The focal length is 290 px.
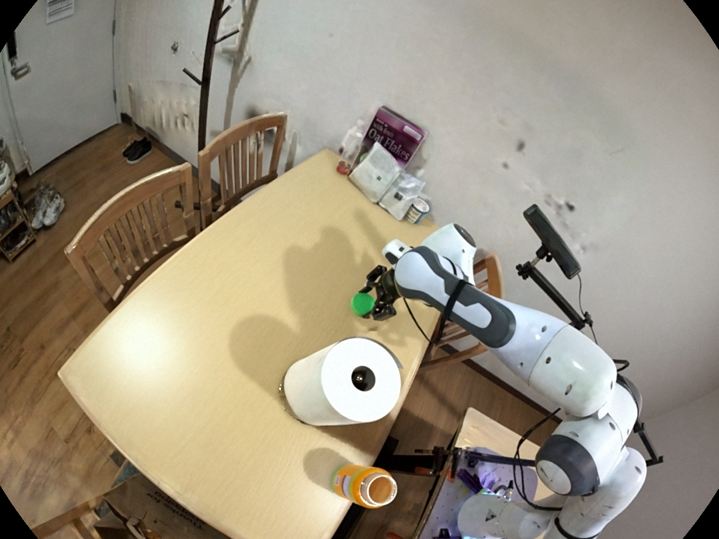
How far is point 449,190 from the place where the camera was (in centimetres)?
112.1

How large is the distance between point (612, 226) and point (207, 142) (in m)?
2.179

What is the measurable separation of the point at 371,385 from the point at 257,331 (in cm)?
36.9

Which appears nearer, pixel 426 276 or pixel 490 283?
pixel 426 276

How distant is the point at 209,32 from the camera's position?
796 millimetres

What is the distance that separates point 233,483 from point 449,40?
4.547 feet

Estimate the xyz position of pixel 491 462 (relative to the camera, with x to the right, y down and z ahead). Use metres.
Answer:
(0.436, 0.640, 0.740)

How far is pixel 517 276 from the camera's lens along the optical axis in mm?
1229

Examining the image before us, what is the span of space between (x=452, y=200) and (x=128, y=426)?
4.310ft

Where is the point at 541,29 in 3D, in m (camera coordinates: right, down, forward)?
(0.573, -0.759, 0.560)

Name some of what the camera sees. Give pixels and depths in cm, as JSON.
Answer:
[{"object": "small white pouch", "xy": [398, 208], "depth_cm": 110.3}, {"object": "wooden chair", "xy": [180, 174], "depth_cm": 73.6}, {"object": "clear bottle", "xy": [345, 169], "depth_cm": 112.7}, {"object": "orange bottle", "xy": [382, 492], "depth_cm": 48.9}, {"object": "white paper towel roll", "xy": [372, 376], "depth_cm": 44.9}, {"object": "white plastic pouch", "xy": [374, 183], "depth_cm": 108.1}]

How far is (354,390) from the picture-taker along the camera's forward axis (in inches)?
16.40

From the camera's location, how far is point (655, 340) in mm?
987

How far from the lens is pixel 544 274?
1150 millimetres

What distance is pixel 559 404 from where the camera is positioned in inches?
11.65

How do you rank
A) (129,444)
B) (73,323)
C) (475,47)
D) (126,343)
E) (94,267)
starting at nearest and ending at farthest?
1. (129,444)
2. (126,343)
3. (475,47)
4. (73,323)
5. (94,267)

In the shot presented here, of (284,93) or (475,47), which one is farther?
(284,93)

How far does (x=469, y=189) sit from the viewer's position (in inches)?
42.40
